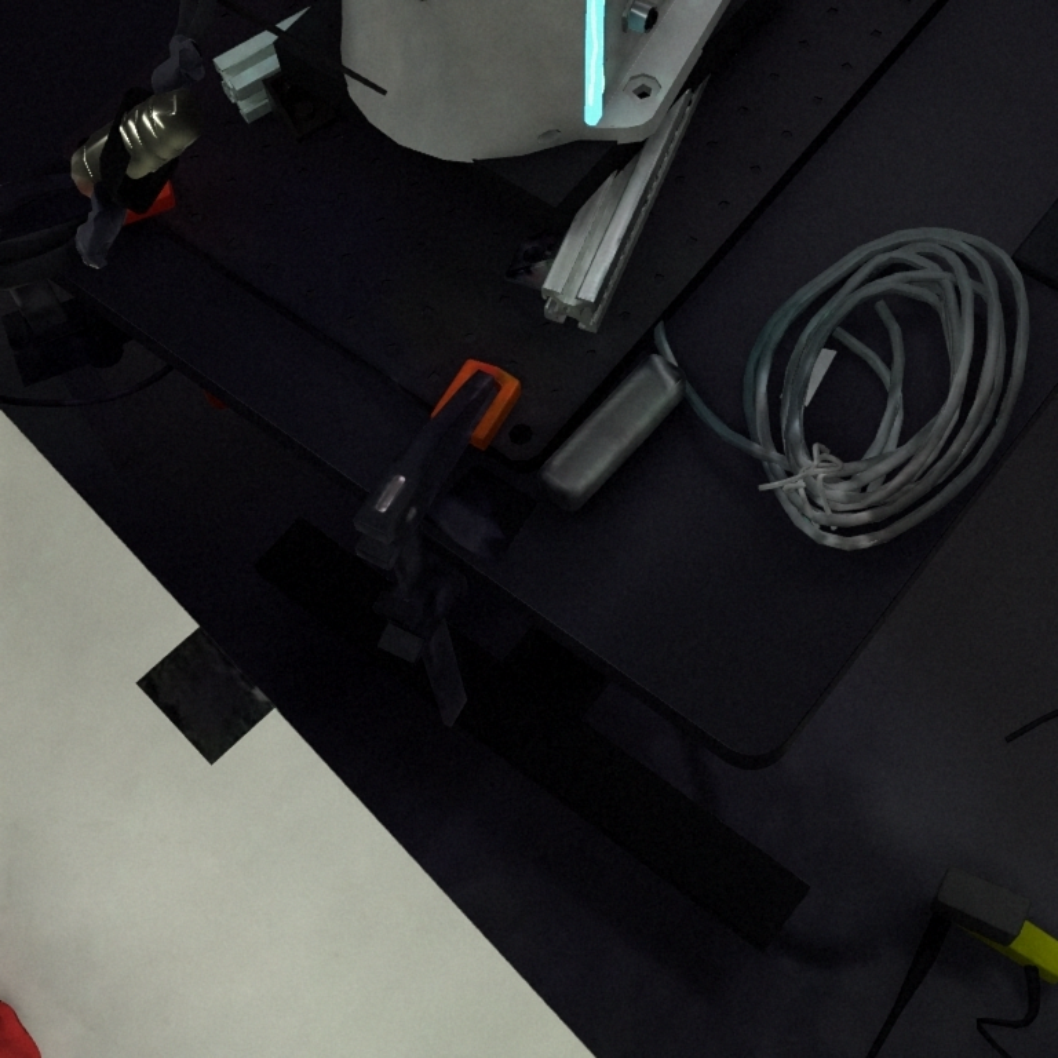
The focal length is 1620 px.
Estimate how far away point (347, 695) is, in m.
1.502
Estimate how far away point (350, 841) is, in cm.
62.6
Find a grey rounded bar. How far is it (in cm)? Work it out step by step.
Location: (571, 475)
Edge pixels: (549, 499), (676, 366)
Span in the image = √((676 − 549)² + (499 − 366)²) = 184 px
True span ≈ 8.2 cm
Depth = focal length × true span / span in the image = 1620 × 8.2 / 184 = 72.2 cm
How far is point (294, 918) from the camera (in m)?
0.614
